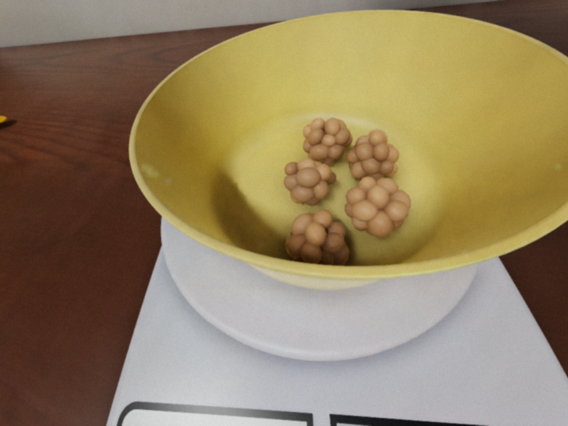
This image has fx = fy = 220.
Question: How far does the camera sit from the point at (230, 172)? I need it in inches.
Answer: 4.4 inches

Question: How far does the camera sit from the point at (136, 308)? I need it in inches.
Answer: 4.6 inches

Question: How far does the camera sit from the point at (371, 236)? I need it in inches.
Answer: 3.4 inches

